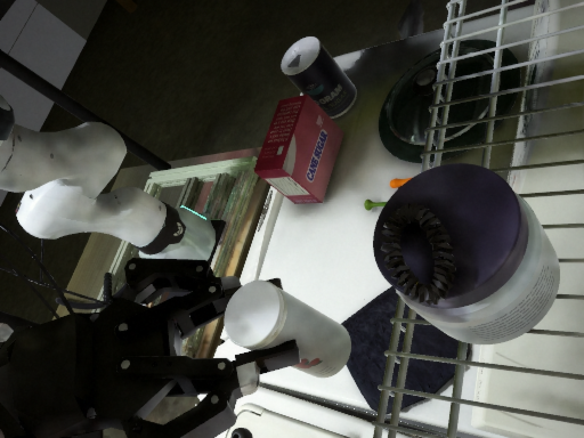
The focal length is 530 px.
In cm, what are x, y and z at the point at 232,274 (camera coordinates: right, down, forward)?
(-13.6, 12.5, 119.3)

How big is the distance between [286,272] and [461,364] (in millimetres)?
578

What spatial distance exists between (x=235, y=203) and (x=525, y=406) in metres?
0.831

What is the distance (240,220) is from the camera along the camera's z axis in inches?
49.21

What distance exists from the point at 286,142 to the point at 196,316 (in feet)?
1.864

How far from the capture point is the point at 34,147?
86.2 cm

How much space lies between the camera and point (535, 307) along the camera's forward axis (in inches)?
12.57

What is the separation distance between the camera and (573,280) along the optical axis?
558mm

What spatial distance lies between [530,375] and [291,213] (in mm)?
527

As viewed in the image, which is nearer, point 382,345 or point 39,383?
point 39,383

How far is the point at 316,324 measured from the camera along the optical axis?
33.4 cm

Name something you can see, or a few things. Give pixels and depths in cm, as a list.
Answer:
- white jar (517,311): 31.1 cm
- dark canister (321,67): 93.0 cm
- pink sugar box (298,139): 89.1 cm
- white cylindrical container (321,351): 33.9 cm

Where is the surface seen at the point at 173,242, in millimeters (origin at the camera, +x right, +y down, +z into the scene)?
(-255, 50, 1136)

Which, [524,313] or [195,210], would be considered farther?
[195,210]

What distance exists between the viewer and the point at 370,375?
0.723 meters

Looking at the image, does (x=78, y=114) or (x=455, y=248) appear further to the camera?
(x=78, y=114)

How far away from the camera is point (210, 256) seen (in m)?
1.202

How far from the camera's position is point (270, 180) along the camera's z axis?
91.6 cm
